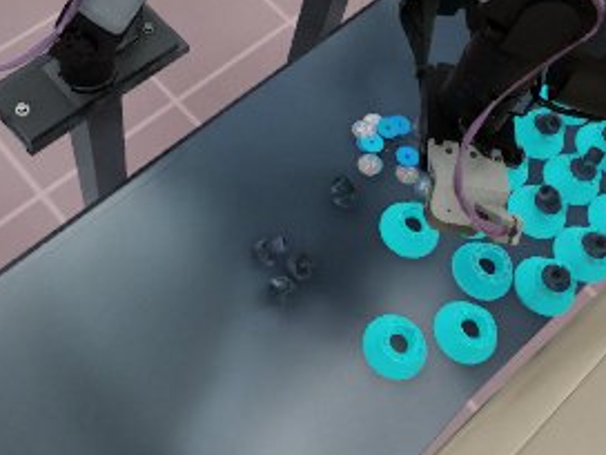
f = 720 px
Work out how far point column 549, row 10 is from the camera's viewpoint. [mm] Just the number.
=> 465
At what distance from the camera does point column 110, row 1 appear? [mm] Just the number.
=> 614
How far away does point column 520, row 386 sit from the point where this was shot? [mm] Just the number.
=> 712
distance camera point column 573, row 79
[mm] Just the number.
=> 534
